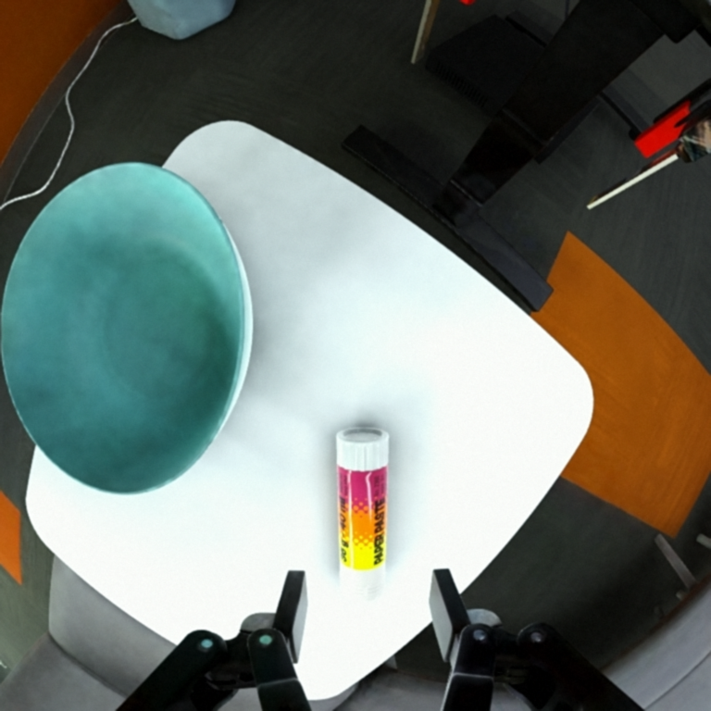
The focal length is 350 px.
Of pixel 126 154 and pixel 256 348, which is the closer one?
pixel 256 348

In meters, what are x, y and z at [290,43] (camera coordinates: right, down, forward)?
(-0.201, -0.960, 0.773)

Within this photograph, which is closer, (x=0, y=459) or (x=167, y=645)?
(x=167, y=645)

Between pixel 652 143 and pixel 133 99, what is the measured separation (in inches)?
52.04

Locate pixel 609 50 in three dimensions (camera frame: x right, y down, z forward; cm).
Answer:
(21.9, -26.3, 16.3)

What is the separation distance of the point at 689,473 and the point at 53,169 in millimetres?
2611

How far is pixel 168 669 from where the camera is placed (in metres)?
0.061

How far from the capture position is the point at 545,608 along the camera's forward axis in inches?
35.49

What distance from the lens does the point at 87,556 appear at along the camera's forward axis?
217mm

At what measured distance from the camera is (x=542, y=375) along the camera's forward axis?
210mm

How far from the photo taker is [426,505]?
0.704ft

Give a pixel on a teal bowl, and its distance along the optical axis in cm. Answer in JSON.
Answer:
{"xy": [134, 305], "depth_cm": 20.0}

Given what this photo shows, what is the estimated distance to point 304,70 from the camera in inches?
30.78

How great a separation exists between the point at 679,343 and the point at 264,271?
1.331 metres

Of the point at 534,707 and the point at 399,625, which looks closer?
the point at 534,707

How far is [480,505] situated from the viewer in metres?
0.215

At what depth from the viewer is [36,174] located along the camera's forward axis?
0.783 meters

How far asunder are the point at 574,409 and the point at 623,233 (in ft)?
3.269
